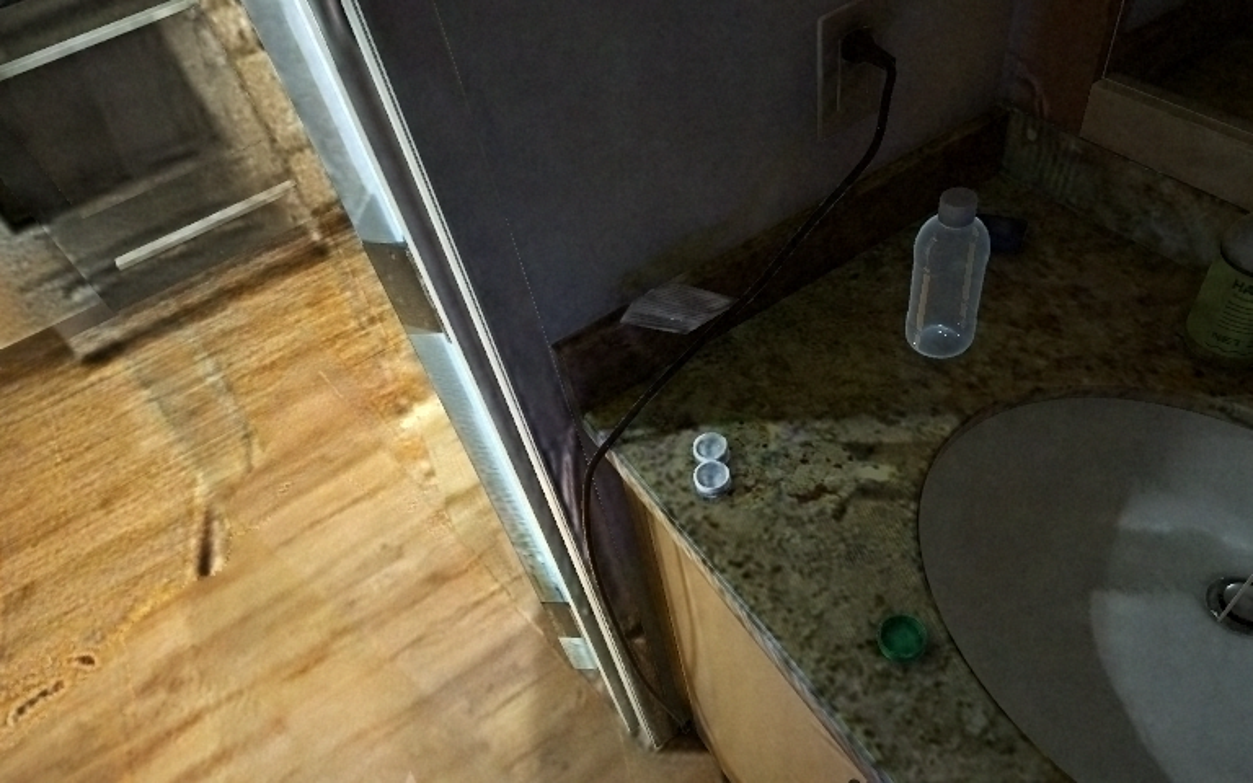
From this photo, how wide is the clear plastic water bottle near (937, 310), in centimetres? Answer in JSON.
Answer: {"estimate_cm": 5.5}
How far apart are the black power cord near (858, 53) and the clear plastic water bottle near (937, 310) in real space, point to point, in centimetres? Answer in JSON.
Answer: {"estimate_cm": 22.8}
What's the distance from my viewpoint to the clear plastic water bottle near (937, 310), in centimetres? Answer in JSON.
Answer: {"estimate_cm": 72.6}
